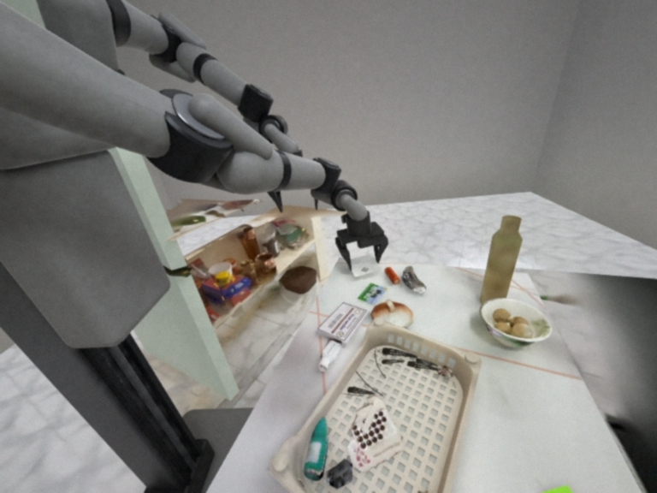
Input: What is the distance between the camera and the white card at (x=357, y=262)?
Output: ~70.1 centimeters
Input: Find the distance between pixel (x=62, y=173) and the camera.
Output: ~35.0 centimeters
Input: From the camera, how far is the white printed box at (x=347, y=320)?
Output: ~53.4 centimeters
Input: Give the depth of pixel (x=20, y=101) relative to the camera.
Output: ~20.7 centimeters
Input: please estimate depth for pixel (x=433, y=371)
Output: ~42.5 centimeters
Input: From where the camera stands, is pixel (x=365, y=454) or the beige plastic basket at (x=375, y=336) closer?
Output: pixel (x=365, y=454)
